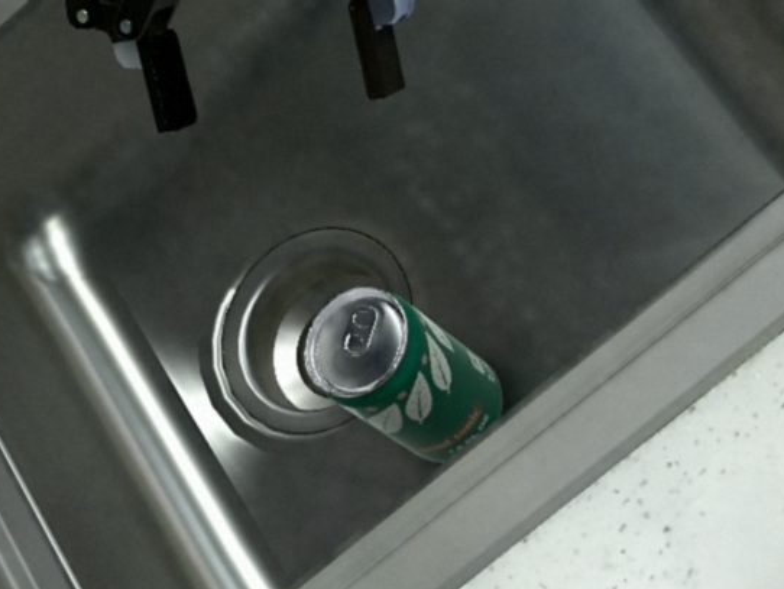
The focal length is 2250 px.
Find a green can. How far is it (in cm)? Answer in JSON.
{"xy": [427, 382], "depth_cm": 104.6}
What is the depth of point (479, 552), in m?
0.953
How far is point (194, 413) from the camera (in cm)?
119.1
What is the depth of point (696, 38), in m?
1.122
